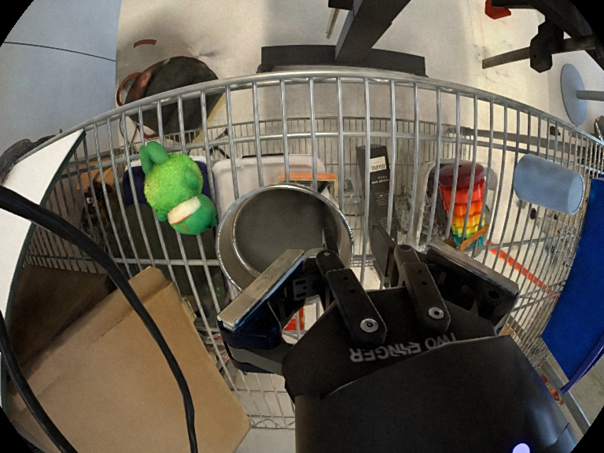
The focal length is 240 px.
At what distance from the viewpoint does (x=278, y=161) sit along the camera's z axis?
1.888ft

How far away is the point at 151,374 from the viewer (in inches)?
6.72

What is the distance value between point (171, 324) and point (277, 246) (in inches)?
5.23

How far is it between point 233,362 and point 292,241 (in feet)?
0.381

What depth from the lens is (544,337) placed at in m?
0.256

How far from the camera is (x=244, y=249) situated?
0.195 metres

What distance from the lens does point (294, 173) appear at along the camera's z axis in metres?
0.586

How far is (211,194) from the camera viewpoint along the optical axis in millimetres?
180

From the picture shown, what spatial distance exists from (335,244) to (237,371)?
1.236 metres

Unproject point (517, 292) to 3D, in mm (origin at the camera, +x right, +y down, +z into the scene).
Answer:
(95, 29, 74)

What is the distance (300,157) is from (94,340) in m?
0.539

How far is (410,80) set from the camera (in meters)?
0.141

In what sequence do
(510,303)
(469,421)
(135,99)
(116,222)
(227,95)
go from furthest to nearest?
(135,99), (116,222), (227,95), (510,303), (469,421)

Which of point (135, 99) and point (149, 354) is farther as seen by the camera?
point (135, 99)

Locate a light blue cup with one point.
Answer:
[540,178]

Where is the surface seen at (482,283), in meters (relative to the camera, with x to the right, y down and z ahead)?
(0.084, 0.026, 0.088)

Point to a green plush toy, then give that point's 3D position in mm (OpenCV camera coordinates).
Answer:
(189,208), at (-79, -13, 156)

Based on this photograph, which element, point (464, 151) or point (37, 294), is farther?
point (464, 151)

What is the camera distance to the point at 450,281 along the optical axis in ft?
0.387
